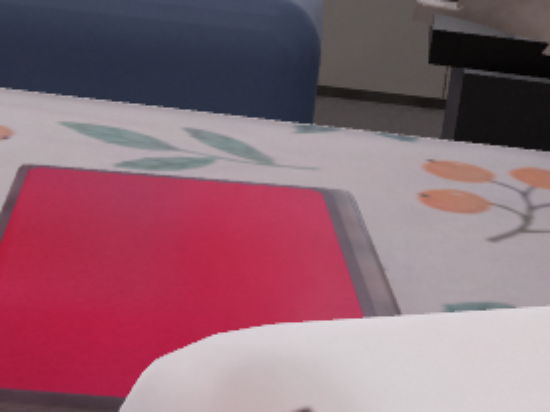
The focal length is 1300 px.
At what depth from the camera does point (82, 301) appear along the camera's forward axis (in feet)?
0.75

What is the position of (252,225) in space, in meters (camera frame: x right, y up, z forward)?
(-0.005, -0.004, 0.277)

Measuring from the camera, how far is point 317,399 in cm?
9.8

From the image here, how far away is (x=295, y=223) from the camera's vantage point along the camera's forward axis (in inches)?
11.07

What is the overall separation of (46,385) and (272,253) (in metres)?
0.08

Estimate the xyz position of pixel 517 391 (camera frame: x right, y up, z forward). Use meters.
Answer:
(0.019, -0.015, 0.103)

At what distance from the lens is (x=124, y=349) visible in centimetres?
21.0

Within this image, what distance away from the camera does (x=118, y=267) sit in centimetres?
24.5

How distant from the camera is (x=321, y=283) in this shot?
0.25m

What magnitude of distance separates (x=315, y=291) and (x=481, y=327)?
13.1cm

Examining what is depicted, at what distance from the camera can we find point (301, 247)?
26.7 centimetres

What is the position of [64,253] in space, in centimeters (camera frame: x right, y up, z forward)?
(-4.1, -0.9, 24.9)

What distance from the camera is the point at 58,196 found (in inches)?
11.10

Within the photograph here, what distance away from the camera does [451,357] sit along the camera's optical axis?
0.11m
